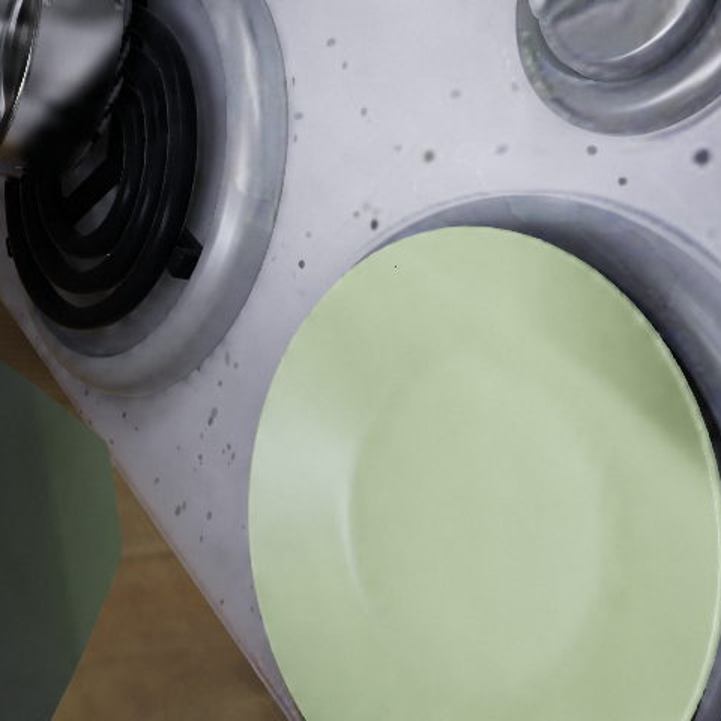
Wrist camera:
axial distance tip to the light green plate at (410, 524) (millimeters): 76
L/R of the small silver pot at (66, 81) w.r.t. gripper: left
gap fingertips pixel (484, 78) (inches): 5.2
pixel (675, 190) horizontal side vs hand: right
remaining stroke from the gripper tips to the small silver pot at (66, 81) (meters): 0.173
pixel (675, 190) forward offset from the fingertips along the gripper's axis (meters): 0.090
